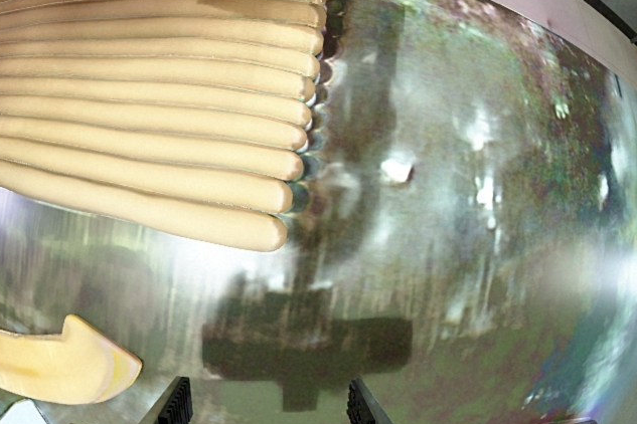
How much should the claw move across and up or down to aim at the dough roll @ (133, 171)? In mm, please. Return JSON. Count left and down as positive.

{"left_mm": 99, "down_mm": -126}

Left of the end effector or right of it, where's point (142, 158)? Return JSON.

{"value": "left"}

How far must I translate sideways so my jaws align with point (55, 384)? In mm, please. Return JSON. Use signs: + is left.

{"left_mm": 197}

wrist view, how much up or down to line the jaws with point (142, 158)? In mm, please. Return JSON. Positive means down.

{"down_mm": -137}

how much further does the gripper need to advance to be level with the dough roll @ (133, 171)
In mm, please. Return JSON.

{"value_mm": 67}

